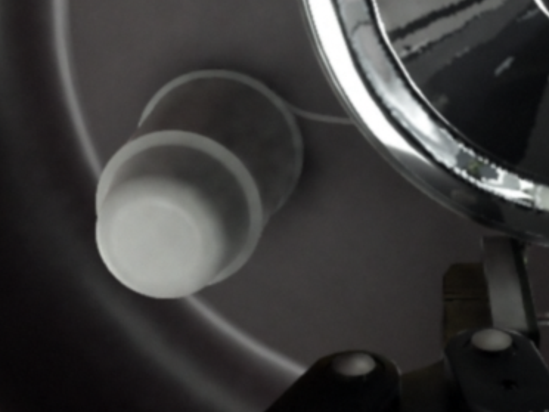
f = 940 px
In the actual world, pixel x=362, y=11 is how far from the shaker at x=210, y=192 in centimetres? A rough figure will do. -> 7 cm
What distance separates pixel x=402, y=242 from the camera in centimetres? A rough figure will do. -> 27 cm
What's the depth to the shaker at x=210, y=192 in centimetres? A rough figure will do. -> 20 cm
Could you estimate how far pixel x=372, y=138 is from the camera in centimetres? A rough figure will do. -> 14 cm
